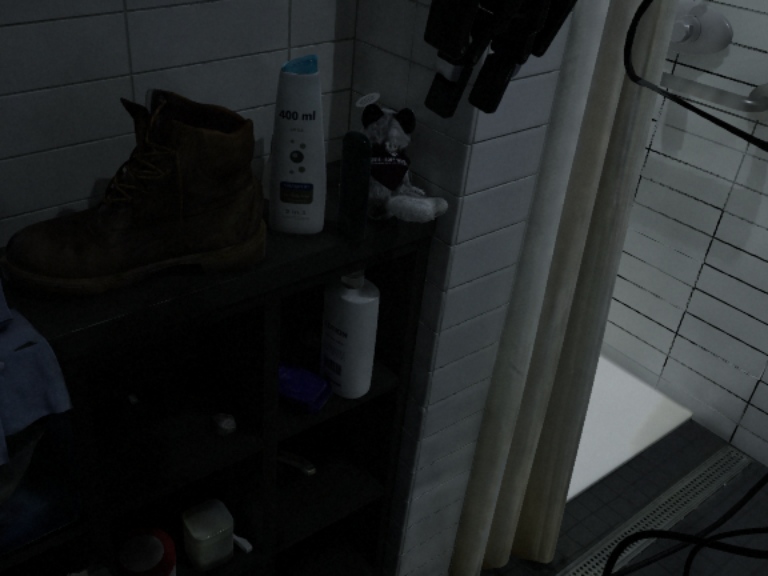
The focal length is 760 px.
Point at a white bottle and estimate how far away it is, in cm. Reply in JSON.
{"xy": [300, 182], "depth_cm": 93.7}
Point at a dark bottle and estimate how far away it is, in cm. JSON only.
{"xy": [356, 195], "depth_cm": 93.1}
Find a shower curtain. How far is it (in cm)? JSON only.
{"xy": [604, 127], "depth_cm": 107.8}
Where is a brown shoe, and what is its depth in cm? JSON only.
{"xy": [167, 192], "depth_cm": 80.1}
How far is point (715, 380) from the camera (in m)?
1.984
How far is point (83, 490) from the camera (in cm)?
91.8
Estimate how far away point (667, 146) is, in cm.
189.8
